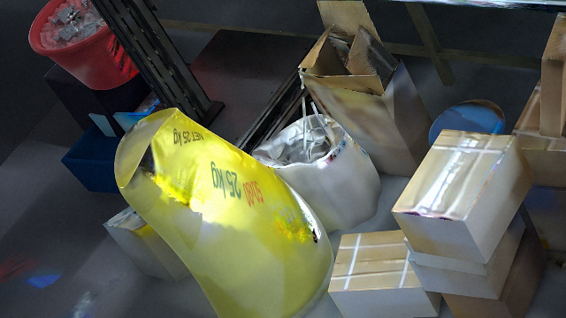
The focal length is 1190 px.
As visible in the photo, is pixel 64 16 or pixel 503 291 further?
pixel 64 16

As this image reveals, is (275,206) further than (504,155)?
Yes

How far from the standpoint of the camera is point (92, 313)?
4.63 metres

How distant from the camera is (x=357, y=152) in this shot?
165.19 inches

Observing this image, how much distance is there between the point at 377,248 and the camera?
3.96 meters

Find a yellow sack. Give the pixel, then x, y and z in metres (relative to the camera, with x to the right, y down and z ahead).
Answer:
(239, 250), at (-0.147, 0.306, 3.979)

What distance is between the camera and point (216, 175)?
3.98m

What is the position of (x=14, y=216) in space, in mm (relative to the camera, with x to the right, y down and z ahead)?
(-1206, 260, 5343)

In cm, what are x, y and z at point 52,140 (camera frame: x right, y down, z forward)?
(-109.6, -8.6, 565.6)

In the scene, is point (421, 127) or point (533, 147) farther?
point (421, 127)

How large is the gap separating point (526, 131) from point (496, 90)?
947 millimetres

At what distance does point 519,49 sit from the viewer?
4637mm

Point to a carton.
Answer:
(511, 301)

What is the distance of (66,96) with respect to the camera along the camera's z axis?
5.14 metres

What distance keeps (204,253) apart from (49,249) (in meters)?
1.31

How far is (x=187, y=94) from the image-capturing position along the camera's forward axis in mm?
4405

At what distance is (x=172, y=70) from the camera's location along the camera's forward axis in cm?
433.3

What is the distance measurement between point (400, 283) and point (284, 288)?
453 mm

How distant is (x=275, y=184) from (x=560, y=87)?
112.6cm
